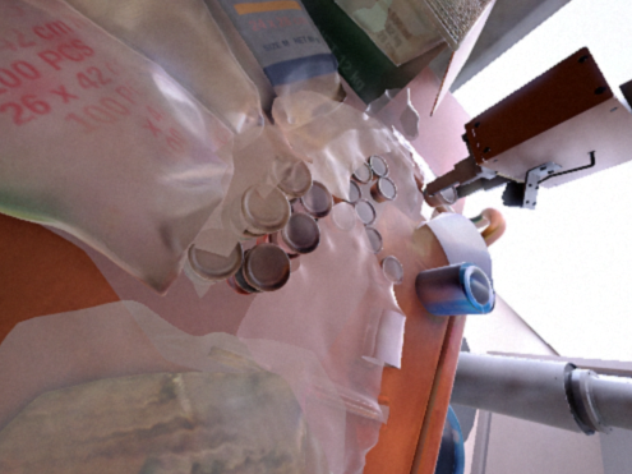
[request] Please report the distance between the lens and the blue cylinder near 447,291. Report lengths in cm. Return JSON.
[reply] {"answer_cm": 36.6}
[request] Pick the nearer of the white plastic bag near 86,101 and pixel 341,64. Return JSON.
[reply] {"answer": "white plastic bag near 86,101"}
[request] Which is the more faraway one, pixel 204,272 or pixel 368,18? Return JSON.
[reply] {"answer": "pixel 368,18"}
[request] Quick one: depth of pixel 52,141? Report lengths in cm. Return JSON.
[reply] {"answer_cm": 14.1}
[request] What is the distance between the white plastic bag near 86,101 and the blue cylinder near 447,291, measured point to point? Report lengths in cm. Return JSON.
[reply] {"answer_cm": 42.0}
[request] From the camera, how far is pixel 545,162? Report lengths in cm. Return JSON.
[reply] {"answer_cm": 25.3}
